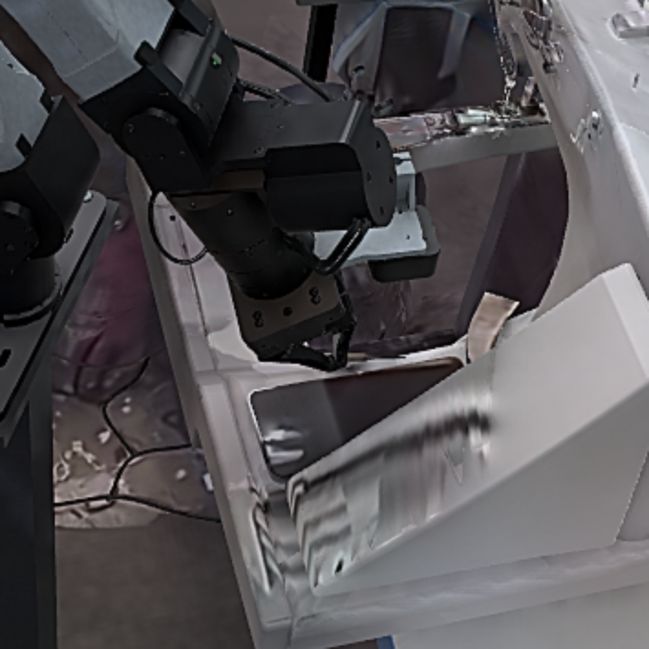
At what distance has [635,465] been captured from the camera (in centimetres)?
99.6

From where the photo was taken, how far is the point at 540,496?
38.93 inches

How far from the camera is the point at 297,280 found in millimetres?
964

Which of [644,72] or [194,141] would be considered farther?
[644,72]

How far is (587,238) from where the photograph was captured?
107.7cm

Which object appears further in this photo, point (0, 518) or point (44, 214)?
point (0, 518)

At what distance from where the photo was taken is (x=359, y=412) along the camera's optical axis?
1.097 metres

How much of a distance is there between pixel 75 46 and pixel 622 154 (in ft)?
1.227

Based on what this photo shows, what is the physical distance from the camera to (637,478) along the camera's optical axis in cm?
100.8

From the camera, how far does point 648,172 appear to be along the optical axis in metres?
0.998

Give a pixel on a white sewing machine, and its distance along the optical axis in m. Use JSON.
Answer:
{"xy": [472, 520], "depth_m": 0.986}

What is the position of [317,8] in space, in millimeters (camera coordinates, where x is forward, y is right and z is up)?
(2338, -10, 469)

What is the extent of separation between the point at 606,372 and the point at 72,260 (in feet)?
1.186

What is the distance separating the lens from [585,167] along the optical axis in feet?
3.526

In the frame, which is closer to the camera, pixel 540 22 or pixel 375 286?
pixel 540 22

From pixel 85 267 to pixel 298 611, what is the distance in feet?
0.888

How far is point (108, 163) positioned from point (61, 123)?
1.020 meters

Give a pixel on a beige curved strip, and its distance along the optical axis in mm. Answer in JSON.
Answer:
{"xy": [485, 329], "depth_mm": 1163}

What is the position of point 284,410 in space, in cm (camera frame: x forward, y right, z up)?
(109.0, -2.8, -5.9)
